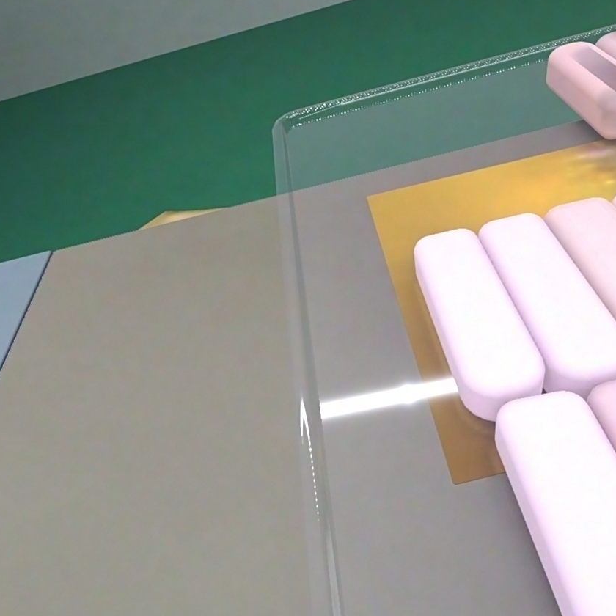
Between point (550, 457) and point (521, 315), the more distant from the lens is point (521, 315).
From the camera's viewpoint, the farther of point (284, 378) and point (212, 232) is point (212, 232).
From the lens, point (120, 331) is about 29.3 centimeters away.
Taking depth into account, point (270, 507) and point (1, 393) are 17.5 centimeters apart.
The nearer to the camera, of point (270, 507) and point (1, 393), is point (270, 507).
Straight-line distance, point (120, 331) to point (550, 457): 22.8 centimeters.
